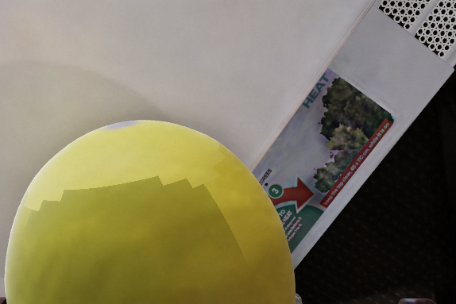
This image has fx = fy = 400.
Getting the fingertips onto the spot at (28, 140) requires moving 5.6 cm left, 3.2 cm up and 3.0 cm forward.
